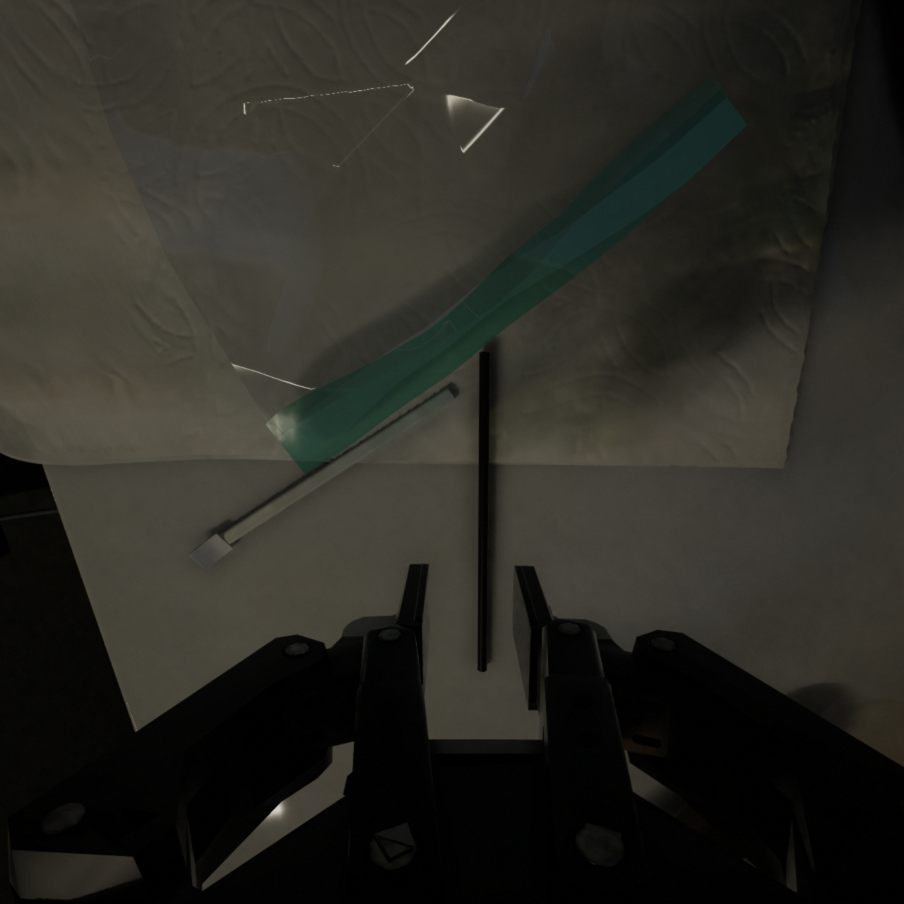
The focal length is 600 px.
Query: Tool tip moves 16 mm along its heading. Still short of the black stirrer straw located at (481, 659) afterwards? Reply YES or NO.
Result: YES
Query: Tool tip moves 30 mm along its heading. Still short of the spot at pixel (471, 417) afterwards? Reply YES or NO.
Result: YES
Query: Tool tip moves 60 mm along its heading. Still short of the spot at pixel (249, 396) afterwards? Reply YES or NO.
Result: NO
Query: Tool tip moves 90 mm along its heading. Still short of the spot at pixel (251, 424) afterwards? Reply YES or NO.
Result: NO
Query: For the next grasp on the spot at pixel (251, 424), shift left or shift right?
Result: Left
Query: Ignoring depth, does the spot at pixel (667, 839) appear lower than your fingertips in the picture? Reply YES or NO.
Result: YES
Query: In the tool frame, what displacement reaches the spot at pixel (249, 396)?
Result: Left: 75 mm, up: 54 mm, forward: 42 mm
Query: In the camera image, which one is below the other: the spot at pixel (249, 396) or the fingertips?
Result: The fingertips
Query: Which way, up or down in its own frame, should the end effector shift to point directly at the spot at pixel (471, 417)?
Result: Up
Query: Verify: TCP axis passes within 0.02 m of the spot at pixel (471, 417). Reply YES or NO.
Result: NO
